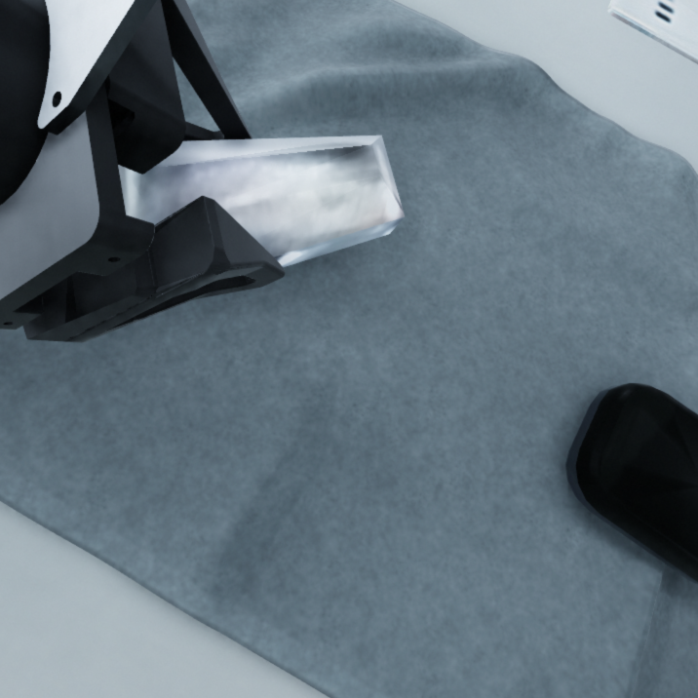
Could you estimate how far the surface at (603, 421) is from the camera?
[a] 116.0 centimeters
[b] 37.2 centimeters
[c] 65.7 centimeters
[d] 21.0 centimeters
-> [d] 21.0 centimeters
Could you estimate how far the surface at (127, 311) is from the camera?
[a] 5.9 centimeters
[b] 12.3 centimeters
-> [b] 12.3 centimeters
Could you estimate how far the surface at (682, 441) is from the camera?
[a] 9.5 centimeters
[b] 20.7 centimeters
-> [b] 20.7 centimeters
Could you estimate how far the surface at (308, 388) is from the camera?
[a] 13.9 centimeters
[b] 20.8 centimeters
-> [b] 20.8 centimeters
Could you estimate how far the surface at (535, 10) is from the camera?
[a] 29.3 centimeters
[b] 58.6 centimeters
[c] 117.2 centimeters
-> [a] 29.3 centimeters
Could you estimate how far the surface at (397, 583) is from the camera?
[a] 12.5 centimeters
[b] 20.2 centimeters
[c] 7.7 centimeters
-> [b] 20.2 centimeters
